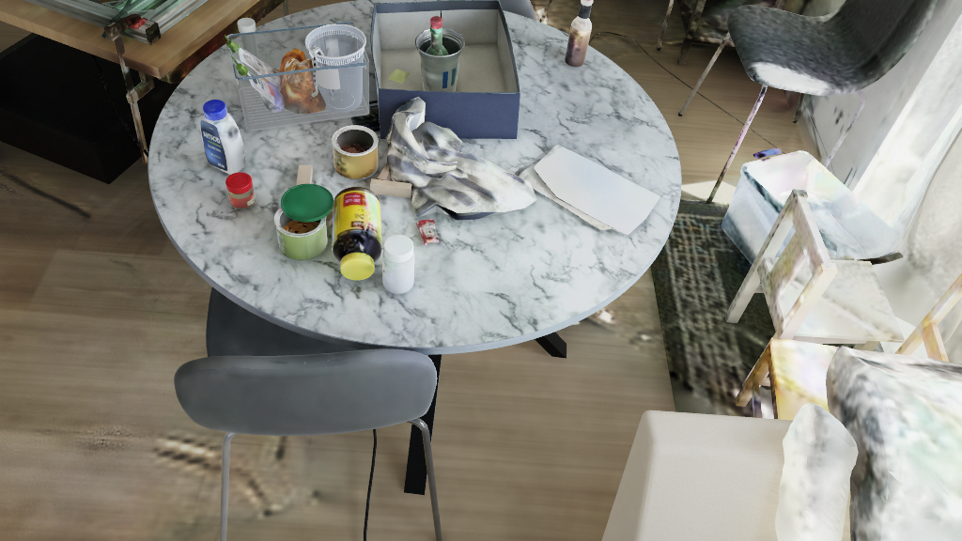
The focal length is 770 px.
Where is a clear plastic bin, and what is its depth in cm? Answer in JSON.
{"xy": [325, 97], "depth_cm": 151.3}
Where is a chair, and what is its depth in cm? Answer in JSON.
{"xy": [254, 398], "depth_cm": 118.4}
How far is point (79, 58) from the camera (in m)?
2.372
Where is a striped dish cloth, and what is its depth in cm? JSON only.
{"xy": [505, 193], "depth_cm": 142.2}
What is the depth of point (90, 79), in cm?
231.1
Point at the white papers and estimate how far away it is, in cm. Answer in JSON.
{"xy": [599, 192], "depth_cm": 146.7}
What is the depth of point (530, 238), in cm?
139.0
